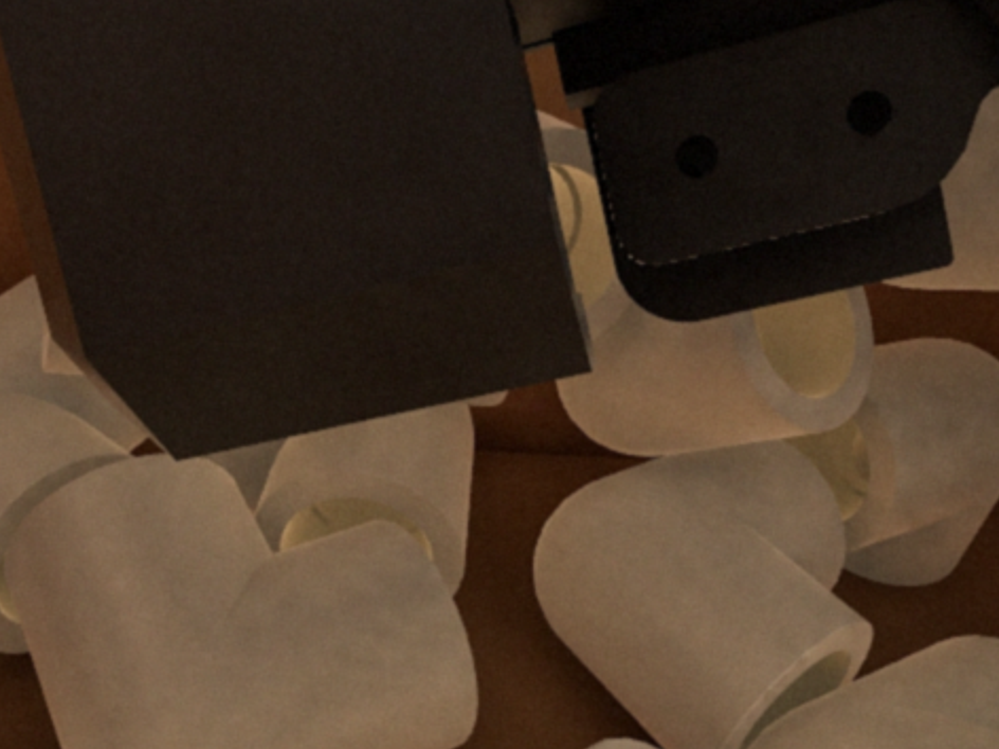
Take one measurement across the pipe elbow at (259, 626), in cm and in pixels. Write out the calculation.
True size ≈ 4.9 cm
Opposite edges: (44, 699), (435, 568)
Size in pixels = √((435 - 44)² + (699 - 568)²) = 412 px
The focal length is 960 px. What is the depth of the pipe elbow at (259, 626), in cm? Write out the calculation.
Depth = focal length × true size / size in pixels = 960 × 4.9 / 412 = 11.4 cm
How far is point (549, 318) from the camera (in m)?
0.065
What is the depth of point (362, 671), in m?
0.114
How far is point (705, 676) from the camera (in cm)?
12.7
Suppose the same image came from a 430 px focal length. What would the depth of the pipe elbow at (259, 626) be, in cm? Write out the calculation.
Depth = focal length × true size / size in pixels = 430 × 4.9 / 412 = 5.1 cm
